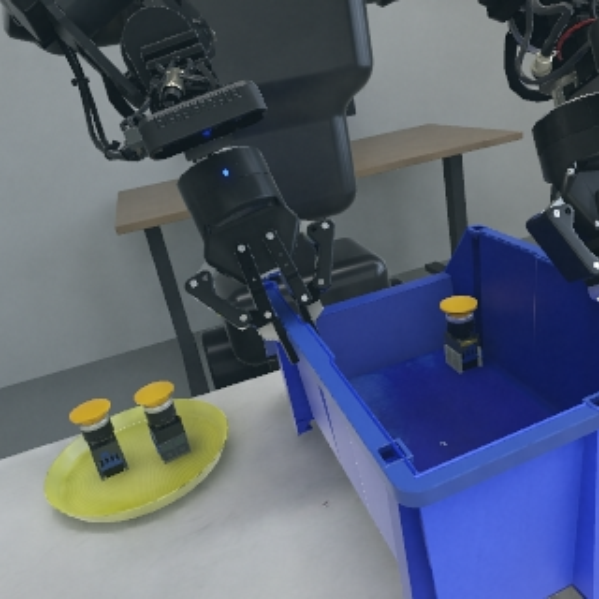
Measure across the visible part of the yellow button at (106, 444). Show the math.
Actual span ≈ 8.1 cm
Opposite edges: (85, 402), (120, 471)
Span in pixels = √((120 - 85)² + (471 - 402)²) = 77 px
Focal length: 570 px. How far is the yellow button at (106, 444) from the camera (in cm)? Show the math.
Distance = focal length · actual span / span in pixels = 570 · 8.1 / 77 = 60.0 cm
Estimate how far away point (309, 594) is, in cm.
42.4
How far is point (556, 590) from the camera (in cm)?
36.8
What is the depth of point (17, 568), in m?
0.498
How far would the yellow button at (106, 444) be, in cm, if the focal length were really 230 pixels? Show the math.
Distance = focal length · actual span / span in pixels = 230 · 8.1 / 77 = 24.2 cm
